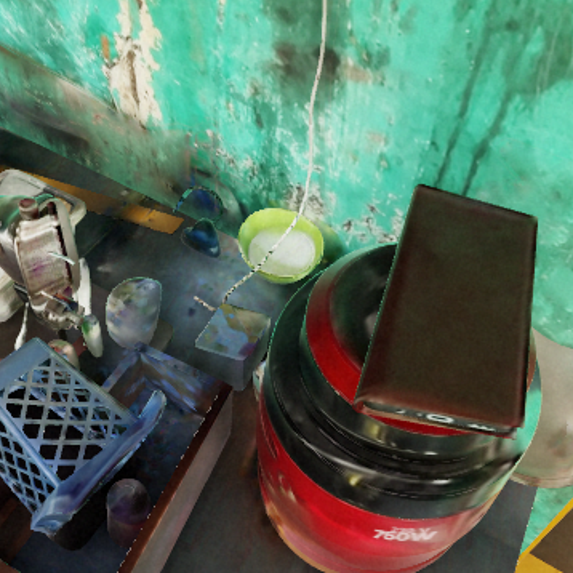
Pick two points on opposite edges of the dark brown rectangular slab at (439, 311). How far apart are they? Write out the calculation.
Real size ~ 9.1 cm
Edge pixels: (383, 296), (529, 337)
Size in the image = sqrt((529 - 383)**2 + (337 - 296)**2) = 152 px
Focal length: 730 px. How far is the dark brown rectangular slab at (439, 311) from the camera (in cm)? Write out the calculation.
Distance from the camera = focal length * real size / size in the image = 730 * 9.1 / 152 = 43.7 cm
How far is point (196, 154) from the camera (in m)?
0.844
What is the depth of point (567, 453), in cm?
70.0
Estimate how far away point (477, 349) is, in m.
0.434
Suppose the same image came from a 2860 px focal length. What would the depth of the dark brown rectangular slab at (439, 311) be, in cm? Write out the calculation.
Distance from the camera = focal length * real size / size in the image = 2860 * 9.1 / 152 = 171.2 cm
